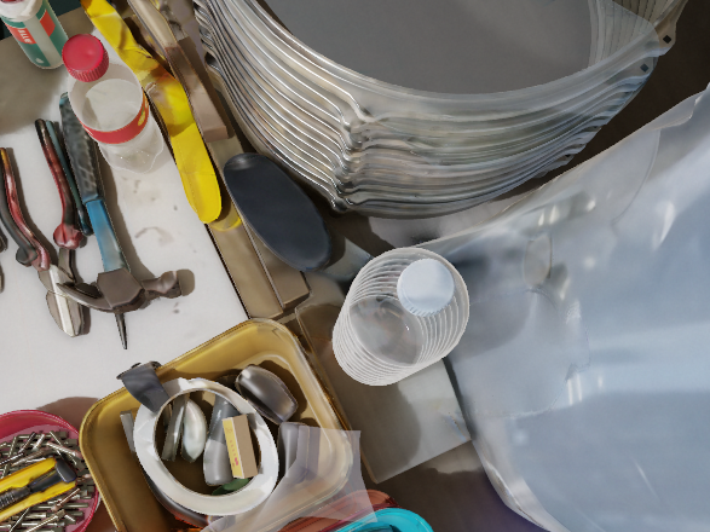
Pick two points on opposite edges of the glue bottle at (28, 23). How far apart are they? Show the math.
Actual span ~ 4.2 cm
Opposite edges: (12, 34), (52, 9)
Span in the image = sqrt((52 - 12)**2 + (34 - 9)**2) = 47 px
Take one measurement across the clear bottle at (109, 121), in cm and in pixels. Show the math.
Actual span ~ 5.7 cm
Opposite edges: (87, 132), (148, 103)
Span in the image = sqrt((148 - 87)**2 + (132 - 103)**2) = 68 px
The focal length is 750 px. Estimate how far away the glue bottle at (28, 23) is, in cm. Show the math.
Depth = focal length * actual span / span in the image = 750 * 4.2 / 47 = 67.0 cm
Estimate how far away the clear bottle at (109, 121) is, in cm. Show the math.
Depth = focal length * actual span / span in the image = 750 * 5.7 / 68 = 62.9 cm
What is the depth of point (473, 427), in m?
0.663
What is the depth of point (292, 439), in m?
0.615
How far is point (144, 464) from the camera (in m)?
0.607
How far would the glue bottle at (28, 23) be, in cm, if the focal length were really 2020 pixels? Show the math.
Depth = focal length * actual span / span in the image = 2020 * 4.2 / 47 = 180.5 cm
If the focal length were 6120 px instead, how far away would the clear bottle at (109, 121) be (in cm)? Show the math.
Depth = focal length * actual span / span in the image = 6120 * 5.7 / 68 = 513.0 cm
